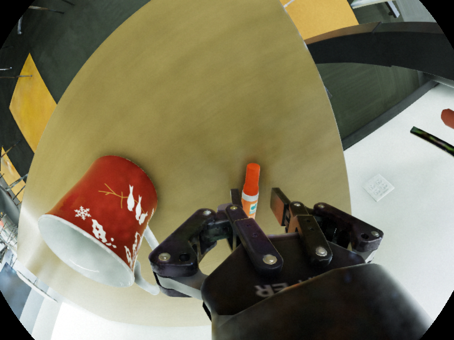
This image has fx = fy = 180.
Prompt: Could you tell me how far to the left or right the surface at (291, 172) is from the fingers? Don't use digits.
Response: right by four centimetres

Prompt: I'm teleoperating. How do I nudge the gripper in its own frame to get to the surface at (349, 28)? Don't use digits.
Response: right by twenty-six centimetres; up by thirty-two centimetres; forward by sixteen centimetres

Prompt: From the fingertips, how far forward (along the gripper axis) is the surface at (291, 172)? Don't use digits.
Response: one centimetre

